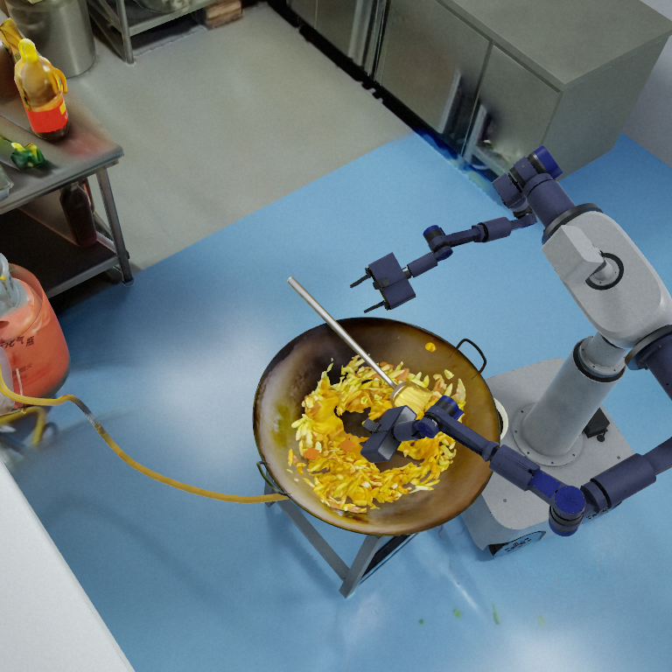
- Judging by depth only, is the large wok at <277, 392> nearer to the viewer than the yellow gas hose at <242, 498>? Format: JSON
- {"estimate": true}
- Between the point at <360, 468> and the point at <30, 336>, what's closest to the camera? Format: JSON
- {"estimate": "point at <360, 468>"}
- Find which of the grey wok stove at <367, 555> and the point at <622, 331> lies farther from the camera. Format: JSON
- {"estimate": "grey wok stove at <367, 555>"}
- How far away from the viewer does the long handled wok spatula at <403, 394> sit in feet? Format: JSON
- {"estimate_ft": 6.9}
